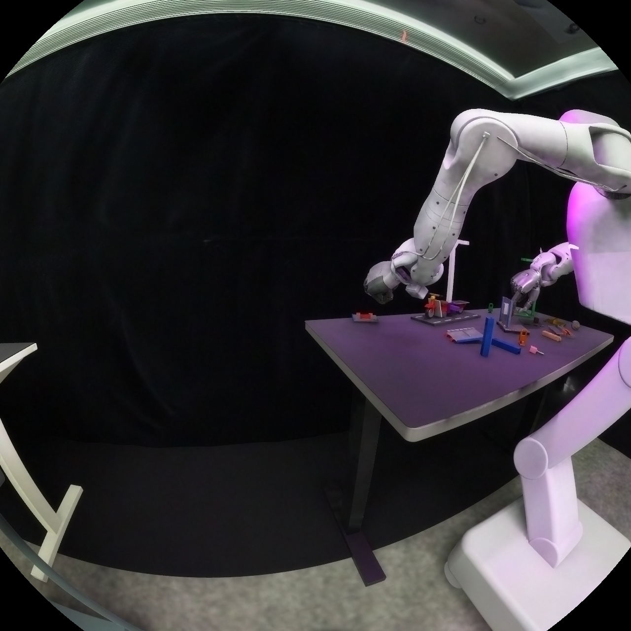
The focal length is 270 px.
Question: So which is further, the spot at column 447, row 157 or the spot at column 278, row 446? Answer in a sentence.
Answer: Of the spot at column 447, row 157 and the spot at column 278, row 446, the one with the larger depth is the spot at column 278, row 446.

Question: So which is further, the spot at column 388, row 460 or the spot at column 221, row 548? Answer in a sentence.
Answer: Of the spot at column 388, row 460 and the spot at column 221, row 548, the one with the larger depth is the spot at column 388, row 460.

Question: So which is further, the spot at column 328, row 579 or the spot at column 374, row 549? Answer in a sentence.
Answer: Of the spot at column 328, row 579 and the spot at column 374, row 549, the one with the larger depth is the spot at column 374, row 549.

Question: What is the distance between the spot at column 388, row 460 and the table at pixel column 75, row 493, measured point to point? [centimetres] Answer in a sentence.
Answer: In the real scene, the spot at column 388, row 460 and the table at pixel column 75, row 493 are separated by 153.7 centimeters, point to point.

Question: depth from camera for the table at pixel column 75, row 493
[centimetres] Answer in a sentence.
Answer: Along the camera's viewing axis, the table at pixel column 75, row 493 is 67.3 centimeters out.

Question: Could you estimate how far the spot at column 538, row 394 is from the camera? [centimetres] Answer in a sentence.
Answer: The picture puts the spot at column 538, row 394 at a depth of 94.6 centimeters.

